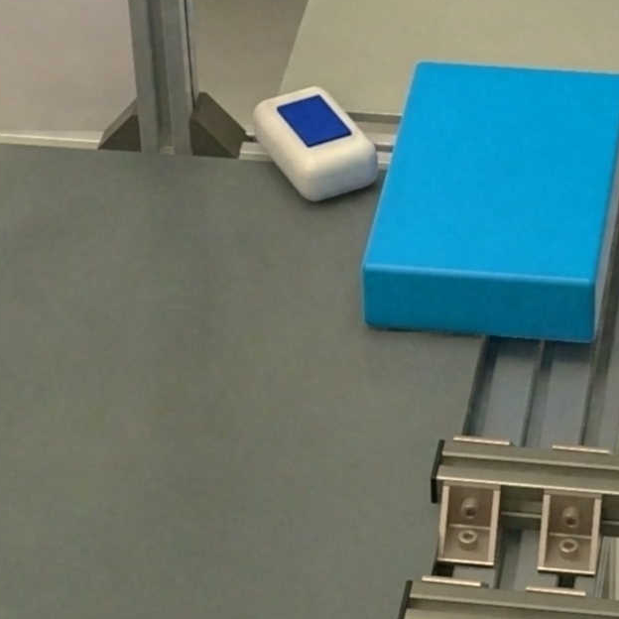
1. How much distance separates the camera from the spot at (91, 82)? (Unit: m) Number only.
1.9
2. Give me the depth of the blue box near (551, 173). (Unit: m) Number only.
1.8
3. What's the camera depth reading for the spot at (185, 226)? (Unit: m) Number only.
1.8
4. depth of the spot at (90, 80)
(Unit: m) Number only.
1.9
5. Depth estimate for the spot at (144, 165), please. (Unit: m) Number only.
1.8
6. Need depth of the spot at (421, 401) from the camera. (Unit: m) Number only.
1.7
